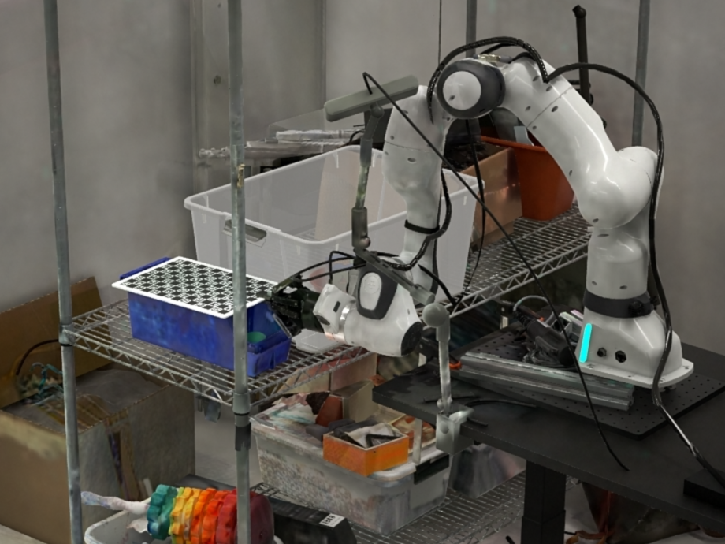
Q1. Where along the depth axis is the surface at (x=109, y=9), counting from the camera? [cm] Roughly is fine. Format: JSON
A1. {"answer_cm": 489}

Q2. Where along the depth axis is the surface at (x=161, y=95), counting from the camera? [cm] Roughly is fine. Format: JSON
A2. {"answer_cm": 508}

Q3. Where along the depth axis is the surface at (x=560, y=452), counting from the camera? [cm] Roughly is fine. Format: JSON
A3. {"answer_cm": 355}

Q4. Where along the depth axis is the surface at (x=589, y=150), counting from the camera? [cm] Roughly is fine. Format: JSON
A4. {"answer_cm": 359}

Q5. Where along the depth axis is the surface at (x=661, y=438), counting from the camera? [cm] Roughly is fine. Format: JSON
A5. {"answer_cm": 361}

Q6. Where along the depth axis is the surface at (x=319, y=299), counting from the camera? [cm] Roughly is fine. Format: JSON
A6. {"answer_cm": 375}

